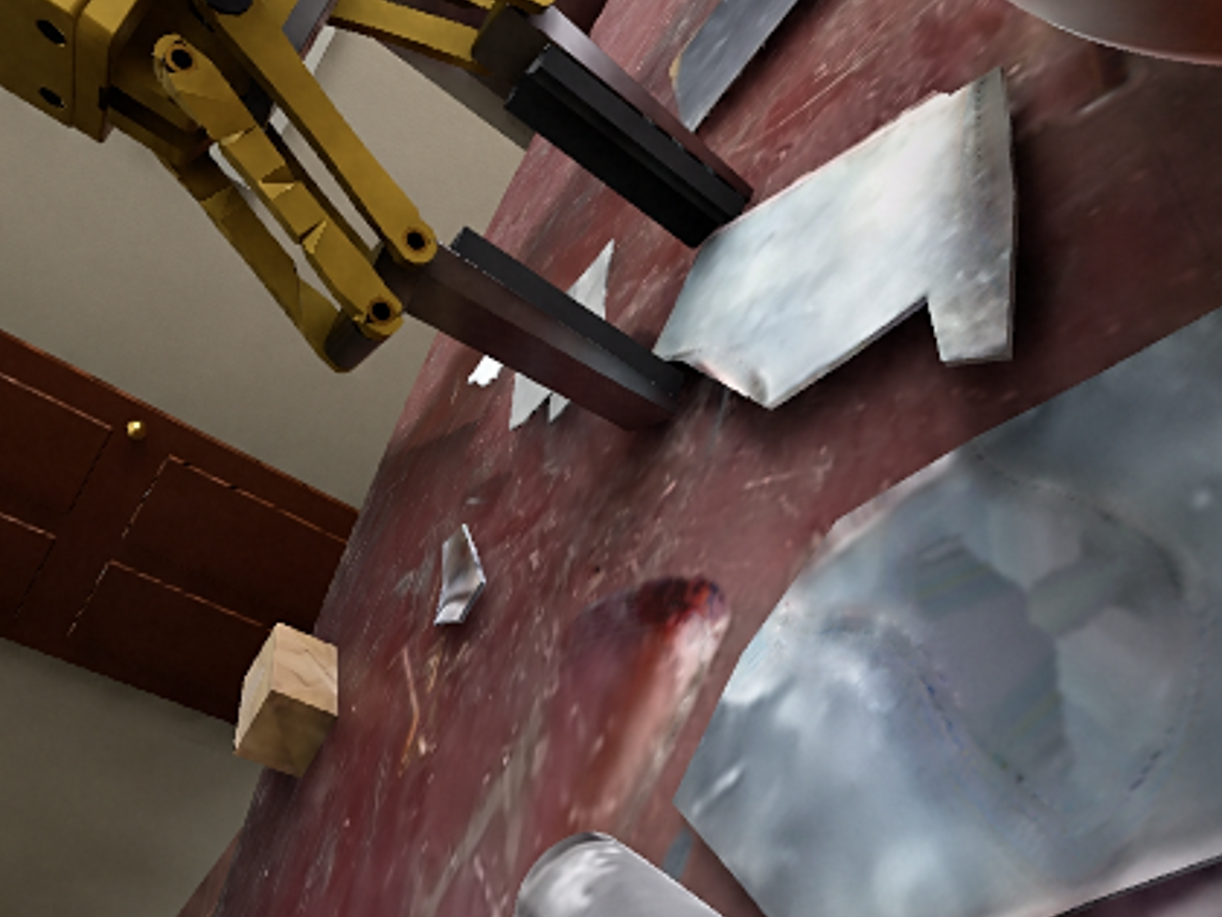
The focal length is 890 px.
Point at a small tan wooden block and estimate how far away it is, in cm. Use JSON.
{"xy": [295, 671], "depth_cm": 35.4}
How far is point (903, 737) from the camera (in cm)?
12.5
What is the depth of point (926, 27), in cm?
21.3
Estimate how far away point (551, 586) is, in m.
0.244
